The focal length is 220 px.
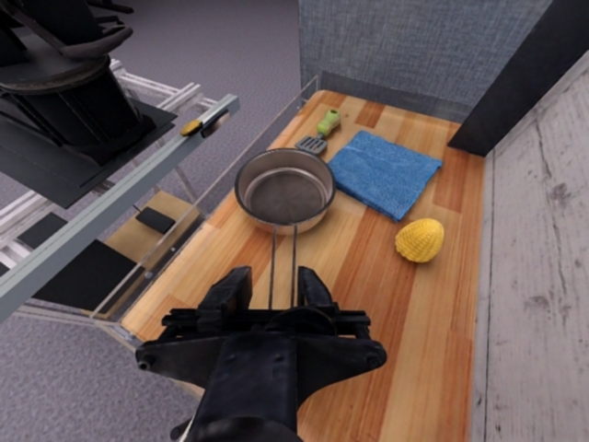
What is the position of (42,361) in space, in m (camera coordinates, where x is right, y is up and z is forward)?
(-0.767, -0.427, 0.661)

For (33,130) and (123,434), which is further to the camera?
(123,434)

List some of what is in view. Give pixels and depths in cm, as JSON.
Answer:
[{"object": "silver vessel", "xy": [281, 205], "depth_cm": 22.9}, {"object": "slotted spatula", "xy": [331, 122], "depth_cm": 28.2}, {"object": "blue folded cloth", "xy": [390, 174], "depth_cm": 24.5}]

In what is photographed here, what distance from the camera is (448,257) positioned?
20.0cm

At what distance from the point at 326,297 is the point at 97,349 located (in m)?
0.93

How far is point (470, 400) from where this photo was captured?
146 mm

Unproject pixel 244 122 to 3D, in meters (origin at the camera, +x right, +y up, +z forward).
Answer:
(-0.299, 0.584, 1.293)

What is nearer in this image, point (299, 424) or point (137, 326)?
point (299, 424)

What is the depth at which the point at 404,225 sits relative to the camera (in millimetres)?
219

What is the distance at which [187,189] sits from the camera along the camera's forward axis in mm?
705

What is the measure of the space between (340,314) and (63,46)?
31.6 centimetres

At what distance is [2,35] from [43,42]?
4.7cm

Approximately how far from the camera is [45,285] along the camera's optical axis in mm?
480

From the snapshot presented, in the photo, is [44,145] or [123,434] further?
[123,434]

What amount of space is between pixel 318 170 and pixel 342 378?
0.615 feet

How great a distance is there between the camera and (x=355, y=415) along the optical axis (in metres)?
0.14

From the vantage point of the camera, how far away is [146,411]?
23.62 inches

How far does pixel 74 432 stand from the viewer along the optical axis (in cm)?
57.7
